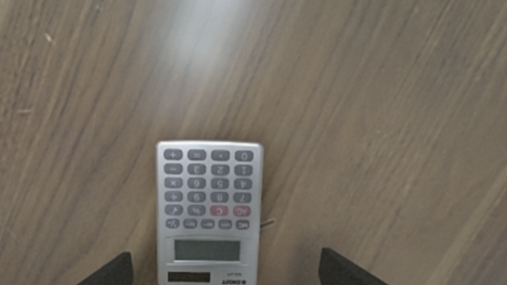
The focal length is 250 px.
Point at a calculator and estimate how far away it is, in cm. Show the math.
Pixel: (217, 214)
Opposite edges: (156, 214), (259, 214)
Span in pixels = 259 - 156 = 103 px
Actual span ≈ 5.6 cm
Distance from the camera = focal length · actual span / span in pixels = 250 · 5.6 / 103 = 13.6 cm
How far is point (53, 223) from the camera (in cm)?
14.5
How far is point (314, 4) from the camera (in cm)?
12.6
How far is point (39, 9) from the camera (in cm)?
12.6
